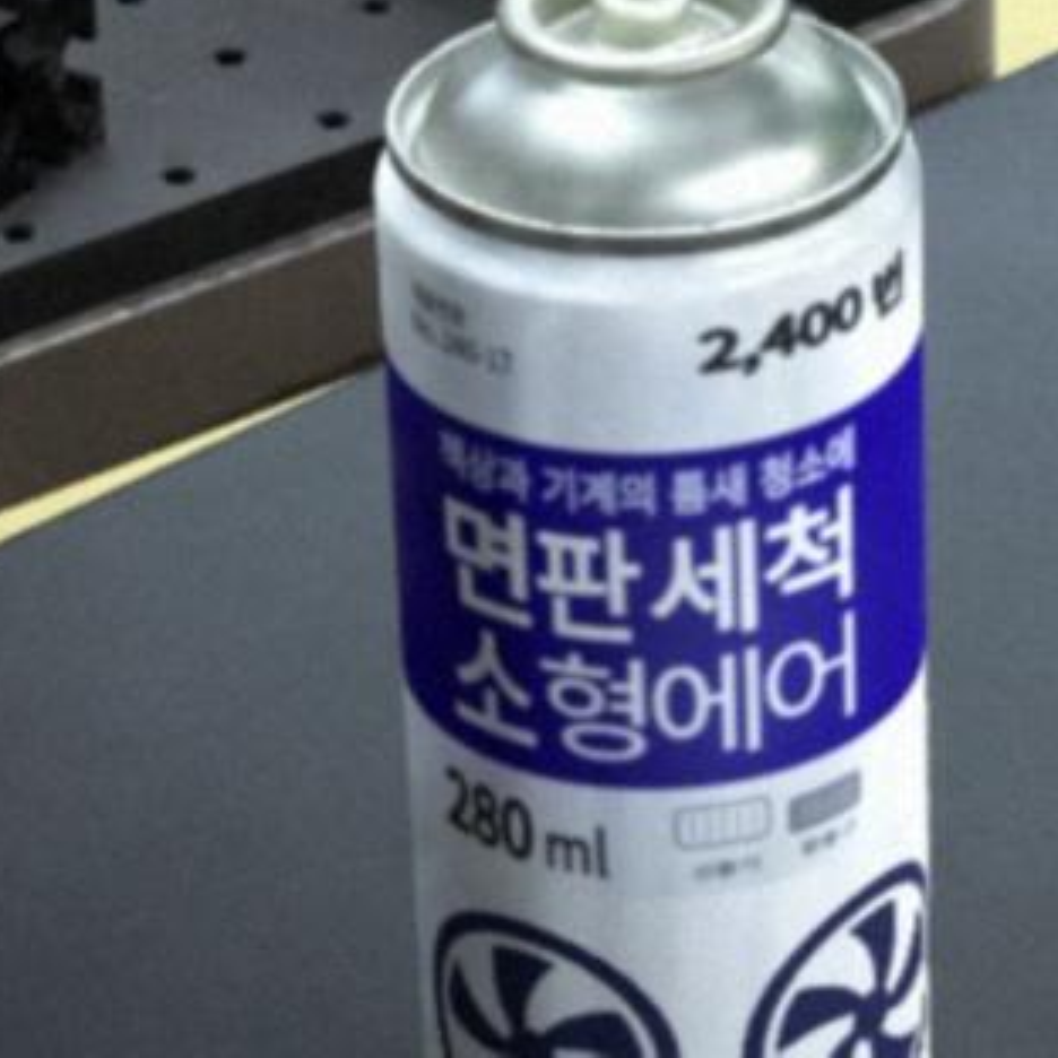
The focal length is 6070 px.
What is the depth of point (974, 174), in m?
1.009
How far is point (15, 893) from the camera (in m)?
0.828
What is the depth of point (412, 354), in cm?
66.4
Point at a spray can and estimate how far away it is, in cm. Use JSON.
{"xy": [622, 140], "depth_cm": 64.8}
